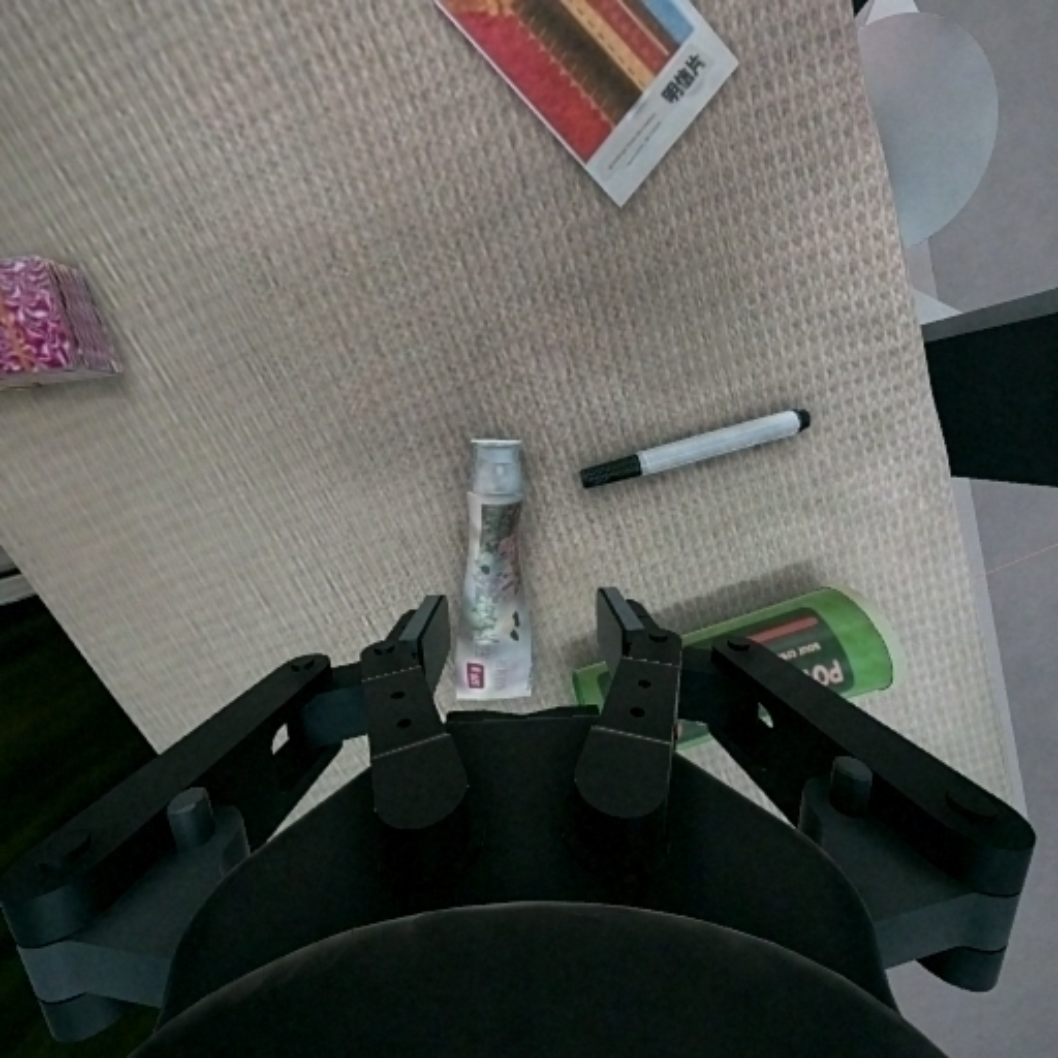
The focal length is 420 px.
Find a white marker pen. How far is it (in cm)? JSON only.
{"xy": [666, 459], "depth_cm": 26.1}
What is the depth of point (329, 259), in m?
0.249
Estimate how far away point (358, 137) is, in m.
0.235
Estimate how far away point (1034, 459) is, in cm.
35.6
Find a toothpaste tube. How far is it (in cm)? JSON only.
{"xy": [499, 480], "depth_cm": 24.1}
